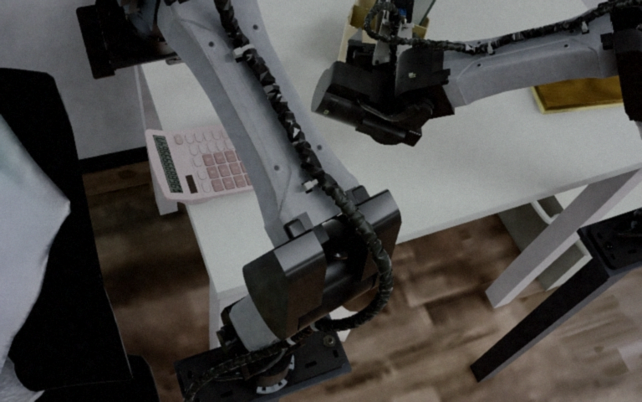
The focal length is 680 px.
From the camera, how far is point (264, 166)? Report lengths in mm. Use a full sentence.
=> The camera sees point (264, 166) at a depth of 437 millimeters.
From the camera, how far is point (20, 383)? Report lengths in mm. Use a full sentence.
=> The camera sees point (20, 383) at a depth of 1051 millimeters.
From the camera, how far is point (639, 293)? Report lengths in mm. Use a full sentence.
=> The camera sees point (639, 293) at a depth of 1860 millimeters.
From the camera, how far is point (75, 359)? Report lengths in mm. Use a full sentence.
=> The camera sees point (75, 359) at a depth of 1052 millimeters.
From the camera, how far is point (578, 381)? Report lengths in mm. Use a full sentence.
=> The camera sees point (578, 381) at a depth of 1713 millimeters.
